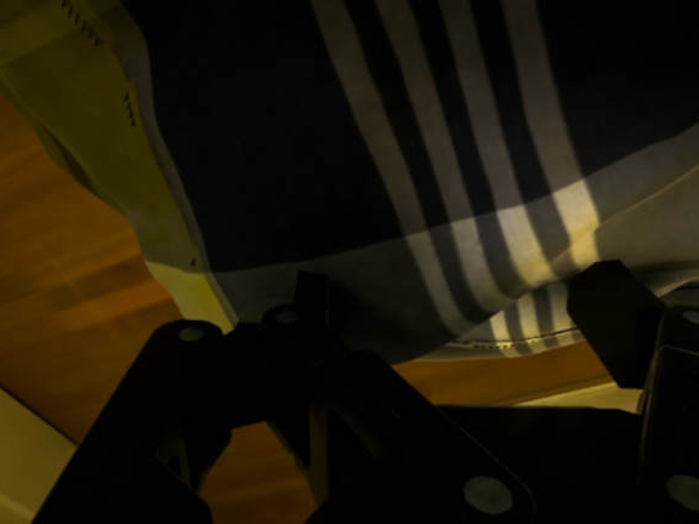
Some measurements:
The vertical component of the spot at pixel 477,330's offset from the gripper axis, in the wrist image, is 1.9 inches down.
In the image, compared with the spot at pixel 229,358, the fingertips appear higher.
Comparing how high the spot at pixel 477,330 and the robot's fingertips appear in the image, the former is lower.
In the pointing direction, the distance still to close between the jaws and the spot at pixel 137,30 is 0.2 inches.
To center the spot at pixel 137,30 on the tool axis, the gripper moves 3.3 inches left and 2.5 inches up.
